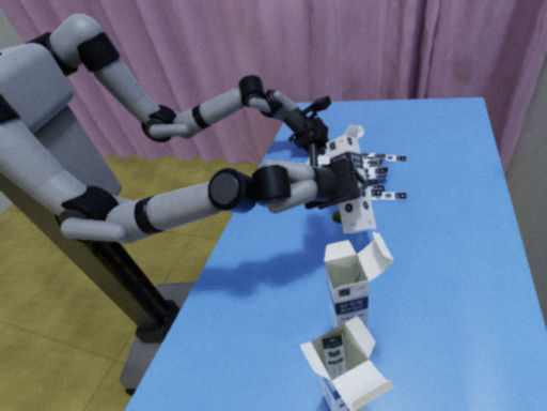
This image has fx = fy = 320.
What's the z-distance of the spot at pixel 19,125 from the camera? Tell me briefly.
The spot at pixel 19,125 sits about 0.51 metres away.
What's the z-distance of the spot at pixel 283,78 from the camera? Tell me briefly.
The spot at pixel 283,78 sits about 1.80 metres away.
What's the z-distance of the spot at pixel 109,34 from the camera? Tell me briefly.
The spot at pixel 109,34 sits about 1.98 metres away.
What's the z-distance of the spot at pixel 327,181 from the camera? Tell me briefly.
The spot at pixel 327,181 sits about 0.51 metres away.
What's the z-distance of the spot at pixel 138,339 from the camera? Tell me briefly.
The spot at pixel 138,339 sits about 1.38 metres away.
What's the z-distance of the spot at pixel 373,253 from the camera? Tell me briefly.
The spot at pixel 373,253 sits about 0.40 metres away.
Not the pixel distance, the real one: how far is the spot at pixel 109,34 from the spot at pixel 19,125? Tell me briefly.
Somewhere around 1.85 metres.
